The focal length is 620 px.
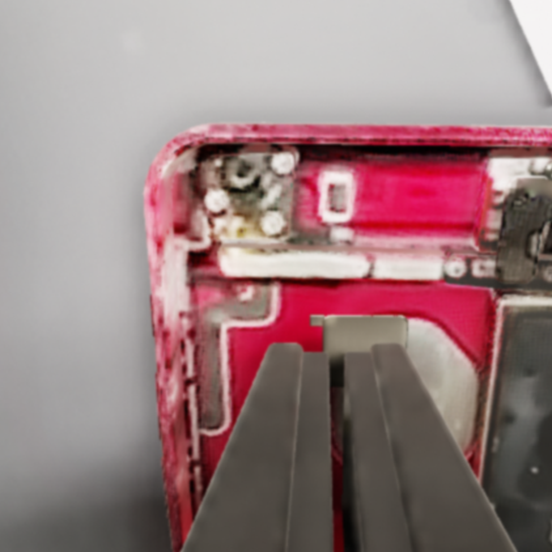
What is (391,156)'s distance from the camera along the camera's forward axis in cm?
7.6

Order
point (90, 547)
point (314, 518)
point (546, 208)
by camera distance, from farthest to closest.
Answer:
point (90, 547)
point (546, 208)
point (314, 518)

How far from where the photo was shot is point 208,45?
0.254 ft

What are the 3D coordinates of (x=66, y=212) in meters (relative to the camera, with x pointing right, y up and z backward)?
(-0.027, 0.008, -0.084)

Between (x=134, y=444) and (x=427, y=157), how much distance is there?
0.058 metres

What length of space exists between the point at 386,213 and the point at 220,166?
2.1 centimetres

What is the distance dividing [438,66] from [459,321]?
3.2cm

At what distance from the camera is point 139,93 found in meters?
0.079

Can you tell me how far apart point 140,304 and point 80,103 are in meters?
0.026

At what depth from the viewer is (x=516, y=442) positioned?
8.1 cm

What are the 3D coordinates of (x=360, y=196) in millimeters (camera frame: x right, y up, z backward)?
(11, 10, -78)

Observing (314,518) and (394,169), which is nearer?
(314,518)

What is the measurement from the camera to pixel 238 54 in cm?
7.7

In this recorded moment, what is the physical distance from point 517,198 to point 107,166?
0.050m

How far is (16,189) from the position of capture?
83mm

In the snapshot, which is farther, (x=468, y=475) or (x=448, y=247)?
(x=448, y=247)

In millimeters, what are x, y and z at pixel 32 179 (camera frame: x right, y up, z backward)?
(-31, 12, -83)

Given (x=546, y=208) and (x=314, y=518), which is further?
(x=546, y=208)

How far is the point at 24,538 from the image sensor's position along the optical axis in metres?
0.097

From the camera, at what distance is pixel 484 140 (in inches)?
2.74

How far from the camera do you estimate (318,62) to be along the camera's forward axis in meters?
0.077

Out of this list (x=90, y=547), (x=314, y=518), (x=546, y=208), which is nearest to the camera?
(x=314, y=518)
